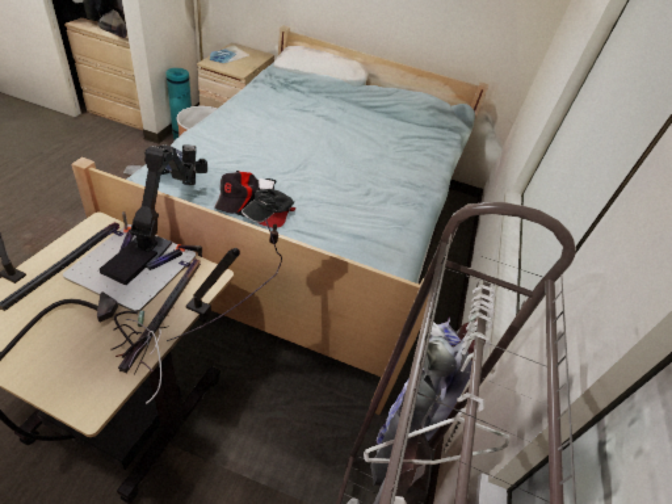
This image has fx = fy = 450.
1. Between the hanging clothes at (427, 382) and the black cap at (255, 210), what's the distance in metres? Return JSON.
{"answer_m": 1.23}
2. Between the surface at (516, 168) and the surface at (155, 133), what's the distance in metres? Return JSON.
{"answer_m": 2.81}
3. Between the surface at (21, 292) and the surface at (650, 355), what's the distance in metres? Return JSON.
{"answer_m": 1.86}
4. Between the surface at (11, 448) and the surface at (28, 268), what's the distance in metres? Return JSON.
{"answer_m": 0.91}
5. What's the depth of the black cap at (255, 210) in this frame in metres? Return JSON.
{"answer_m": 2.08}
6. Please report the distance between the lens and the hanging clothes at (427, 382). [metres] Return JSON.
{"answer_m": 1.15}
